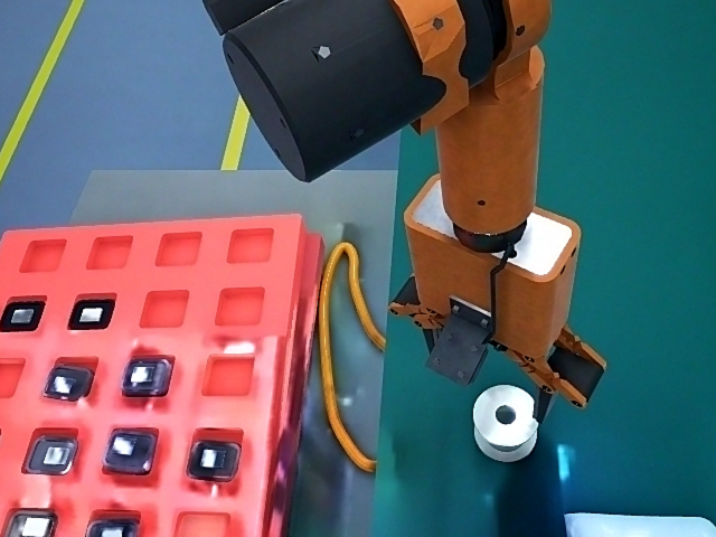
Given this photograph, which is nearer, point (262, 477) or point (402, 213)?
point (262, 477)

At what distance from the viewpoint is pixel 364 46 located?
0.681 feet

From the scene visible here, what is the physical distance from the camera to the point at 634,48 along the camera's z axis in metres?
0.80

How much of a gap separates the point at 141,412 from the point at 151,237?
0.22 m

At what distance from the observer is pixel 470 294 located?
0.38m

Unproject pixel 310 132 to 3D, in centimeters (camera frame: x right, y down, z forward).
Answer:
(-1.4, -4.0, 20.9)

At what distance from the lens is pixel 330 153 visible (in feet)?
0.72

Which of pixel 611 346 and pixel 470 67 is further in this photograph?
pixel 611 346

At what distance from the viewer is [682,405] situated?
0.57 m

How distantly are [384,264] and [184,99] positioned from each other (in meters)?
1.40

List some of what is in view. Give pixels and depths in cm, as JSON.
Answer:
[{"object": "red tray", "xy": [310, 291], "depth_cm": 76.6}, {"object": "empty white reel", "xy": [502, 425], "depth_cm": 54.2}, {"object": "yellow-orange cord", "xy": [323, 329], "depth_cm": 78.2}]

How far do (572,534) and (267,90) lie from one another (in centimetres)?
43.1

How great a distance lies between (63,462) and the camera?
670mm

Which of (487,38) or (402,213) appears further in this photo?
(402,213)

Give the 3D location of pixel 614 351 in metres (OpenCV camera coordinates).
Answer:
(0.218, 0.071, 0.603)

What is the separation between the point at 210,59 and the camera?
2.10 meters

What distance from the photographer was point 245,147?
1.88 metres

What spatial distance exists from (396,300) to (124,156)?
5.384 ft
